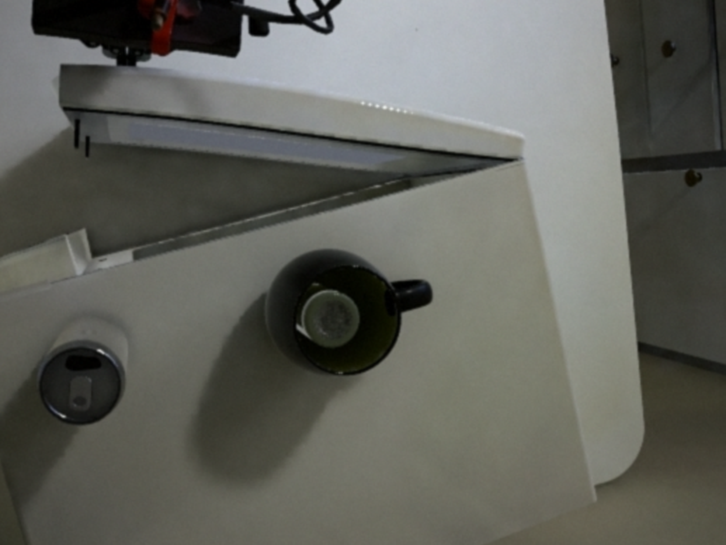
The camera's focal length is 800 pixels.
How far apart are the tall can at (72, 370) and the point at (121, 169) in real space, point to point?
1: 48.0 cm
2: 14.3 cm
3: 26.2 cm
1
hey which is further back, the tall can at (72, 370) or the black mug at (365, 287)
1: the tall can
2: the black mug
2
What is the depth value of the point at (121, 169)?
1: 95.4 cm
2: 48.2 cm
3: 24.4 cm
1
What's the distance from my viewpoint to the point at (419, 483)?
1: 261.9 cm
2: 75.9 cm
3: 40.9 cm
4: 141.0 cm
2
